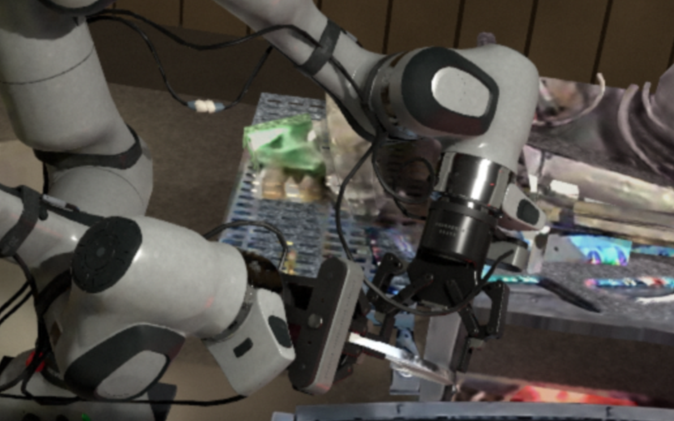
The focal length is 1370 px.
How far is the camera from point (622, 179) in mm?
2130

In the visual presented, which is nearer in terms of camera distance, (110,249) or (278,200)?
(110,249)

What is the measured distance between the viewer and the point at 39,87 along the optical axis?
1.399 m

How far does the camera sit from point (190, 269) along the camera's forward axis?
1.146 meters

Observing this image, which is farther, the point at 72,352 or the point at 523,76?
the point at 523,76

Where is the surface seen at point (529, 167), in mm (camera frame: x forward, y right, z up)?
(2154, 304, 68)

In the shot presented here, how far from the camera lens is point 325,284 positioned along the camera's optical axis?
47.70 inches

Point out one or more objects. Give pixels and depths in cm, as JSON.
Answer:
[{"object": "green plastic bag", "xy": [278, 140], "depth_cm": 215.2}]

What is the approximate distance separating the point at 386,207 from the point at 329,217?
9.2cm

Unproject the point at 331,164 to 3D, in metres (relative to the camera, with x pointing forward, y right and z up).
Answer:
(2.147, -0.008, 0.072)

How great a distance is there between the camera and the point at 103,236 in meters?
1.136

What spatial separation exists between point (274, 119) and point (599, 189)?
0.535 metres

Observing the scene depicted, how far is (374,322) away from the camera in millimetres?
1864

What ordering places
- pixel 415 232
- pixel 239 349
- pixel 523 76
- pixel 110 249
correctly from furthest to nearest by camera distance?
pixel 415 232 > pixel 523 76 > pixel 239 349 > pixel 110 249

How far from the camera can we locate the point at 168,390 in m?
1.799

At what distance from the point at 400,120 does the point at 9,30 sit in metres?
0.412

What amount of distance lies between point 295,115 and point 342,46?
2.440 feet

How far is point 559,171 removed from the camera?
7.018 feet
